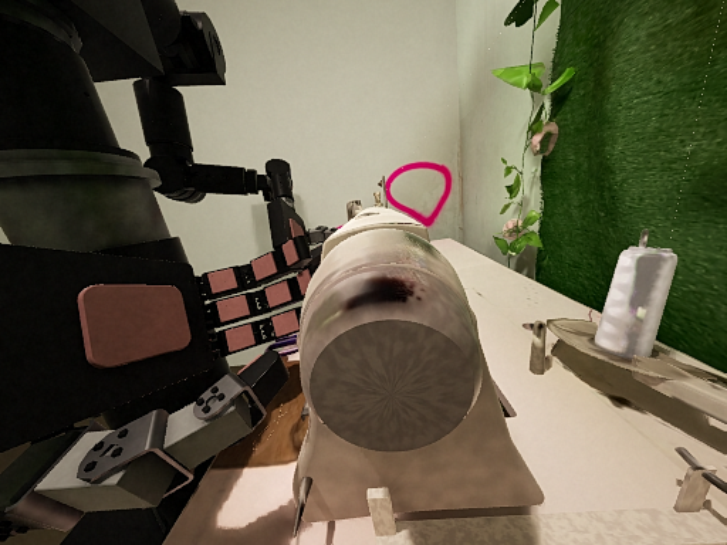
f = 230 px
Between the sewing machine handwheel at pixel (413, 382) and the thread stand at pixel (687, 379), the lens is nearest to the sewing machine handwheel.
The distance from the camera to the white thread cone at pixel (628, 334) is 227 mm.
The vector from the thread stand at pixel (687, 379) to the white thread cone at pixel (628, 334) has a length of 48 mm.
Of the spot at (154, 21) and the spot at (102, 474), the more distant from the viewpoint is the spot at (154, 21).
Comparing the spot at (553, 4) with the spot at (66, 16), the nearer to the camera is the spot at (66, 16).
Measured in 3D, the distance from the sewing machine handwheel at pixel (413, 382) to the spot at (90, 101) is 490 mm.
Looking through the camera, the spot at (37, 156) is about 244 mm away.
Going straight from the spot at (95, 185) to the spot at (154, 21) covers 485 mm.
